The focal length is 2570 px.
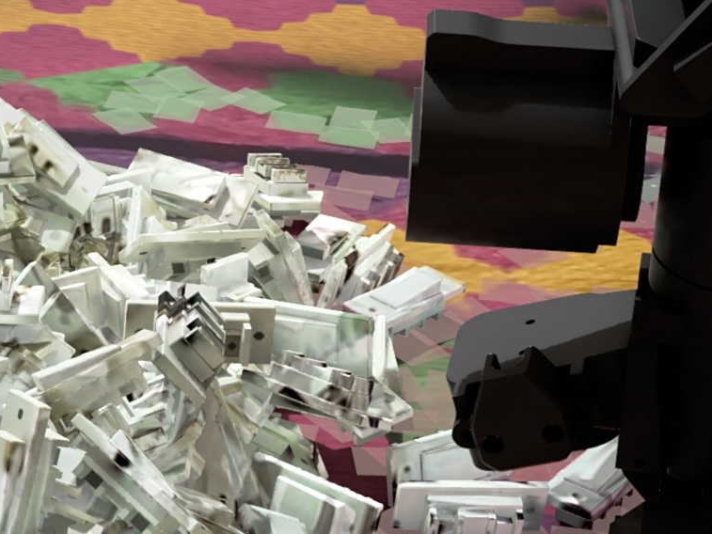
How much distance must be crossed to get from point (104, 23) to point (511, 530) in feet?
1.706

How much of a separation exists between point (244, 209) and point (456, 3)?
0.400 meters

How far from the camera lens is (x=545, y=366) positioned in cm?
75.1

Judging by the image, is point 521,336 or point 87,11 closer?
point 521,336

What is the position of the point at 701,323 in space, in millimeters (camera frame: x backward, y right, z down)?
(-741, 100, 16)

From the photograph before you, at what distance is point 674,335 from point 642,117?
0.221 ft

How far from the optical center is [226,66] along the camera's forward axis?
1.335 m

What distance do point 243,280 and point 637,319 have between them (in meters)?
0.299

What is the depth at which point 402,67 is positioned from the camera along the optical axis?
1354 millimetres

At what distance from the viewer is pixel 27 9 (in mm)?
1381

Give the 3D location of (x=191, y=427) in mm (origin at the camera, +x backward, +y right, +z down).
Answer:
(-867, -56, 54)

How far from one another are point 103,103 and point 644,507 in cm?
60.1

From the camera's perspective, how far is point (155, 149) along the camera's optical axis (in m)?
1.235

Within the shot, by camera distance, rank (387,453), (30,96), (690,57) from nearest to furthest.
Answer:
(690,57)
(387,453)
(30,96)

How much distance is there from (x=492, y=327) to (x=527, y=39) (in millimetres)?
109

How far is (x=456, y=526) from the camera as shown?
0.936 metres

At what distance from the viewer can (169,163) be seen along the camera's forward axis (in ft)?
3.580

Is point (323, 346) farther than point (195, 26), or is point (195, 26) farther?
point (195, 26)

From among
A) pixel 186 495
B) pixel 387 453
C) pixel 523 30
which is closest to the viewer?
pixel 523 30

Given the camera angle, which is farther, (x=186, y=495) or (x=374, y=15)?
(x=374, y=15)

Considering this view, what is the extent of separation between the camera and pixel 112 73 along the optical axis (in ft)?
4.307

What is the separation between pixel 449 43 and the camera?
0.721 m

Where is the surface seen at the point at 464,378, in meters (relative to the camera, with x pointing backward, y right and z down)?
(-0.769, 0.032, 0.033)
